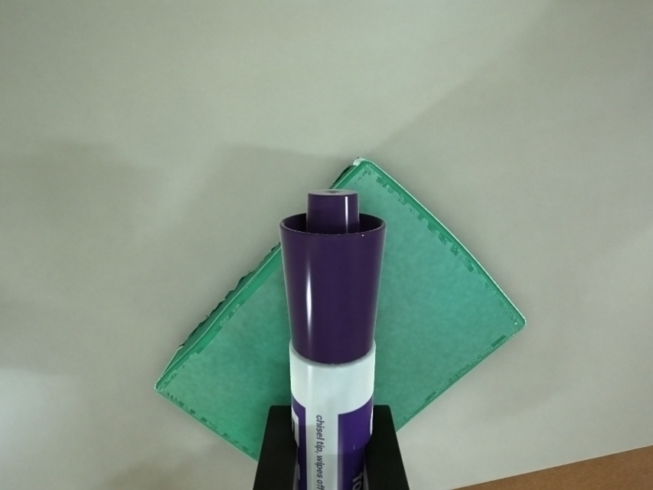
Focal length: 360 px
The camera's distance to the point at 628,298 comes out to 11 cm.
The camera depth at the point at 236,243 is 11 cm.
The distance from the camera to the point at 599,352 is 12 cm.
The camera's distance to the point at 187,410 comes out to 10 cm.
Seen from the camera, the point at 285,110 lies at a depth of 10 cm.
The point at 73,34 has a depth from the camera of 9 cm.
